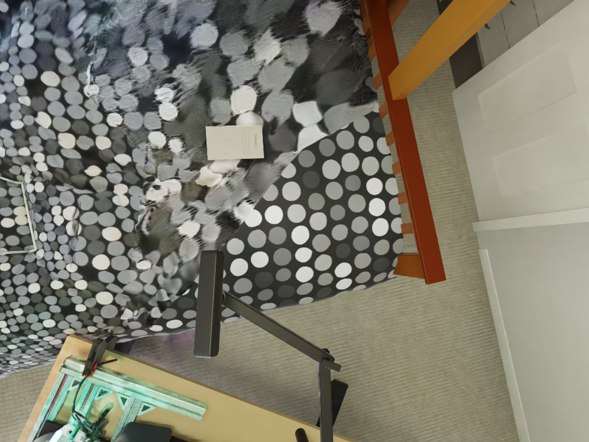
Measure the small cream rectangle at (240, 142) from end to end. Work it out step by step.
True size ≈ 17.3 cm
Endpoints: (206, 143), (262, 142)
Apparent size = √((262 - 206)² + (143 - 142)²) = 56 px
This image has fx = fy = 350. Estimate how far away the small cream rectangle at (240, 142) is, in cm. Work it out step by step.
Depth = focal length · true size / apparent size = 350 · 17.3 / 56 = 108.1 cm
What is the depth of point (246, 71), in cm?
110.0
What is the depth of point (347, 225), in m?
1.147
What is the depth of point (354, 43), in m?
1.161
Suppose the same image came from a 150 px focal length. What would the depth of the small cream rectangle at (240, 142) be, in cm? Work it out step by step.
Depth = focal length · true size / apparent size = 150 · 17.3 / 56 = 46.3 cm
